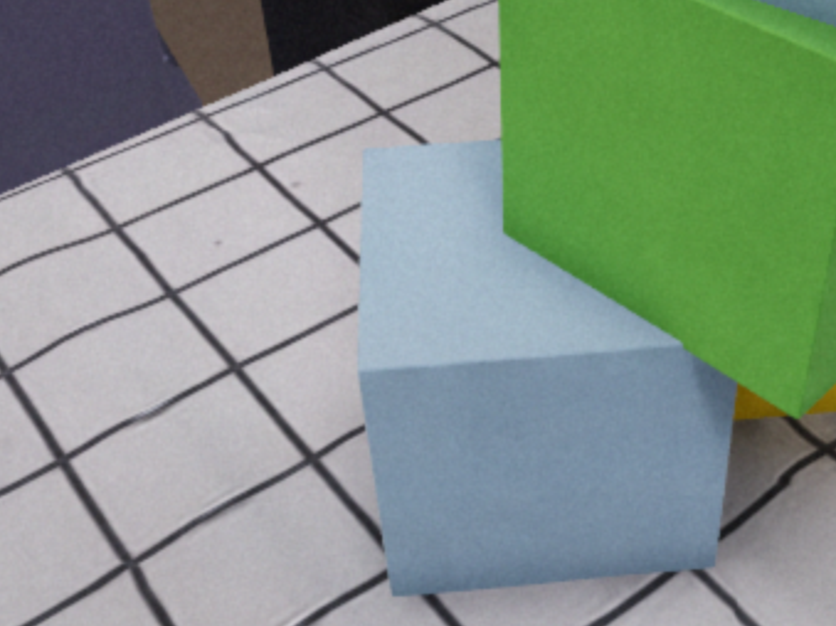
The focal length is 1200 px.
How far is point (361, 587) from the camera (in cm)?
25.6
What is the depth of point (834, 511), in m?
0.27
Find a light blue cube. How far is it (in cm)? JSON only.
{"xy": [487, 356], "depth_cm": 21.5}
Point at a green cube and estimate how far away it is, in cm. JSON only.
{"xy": [822, 232], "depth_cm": 17.9}
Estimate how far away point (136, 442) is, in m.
0.29
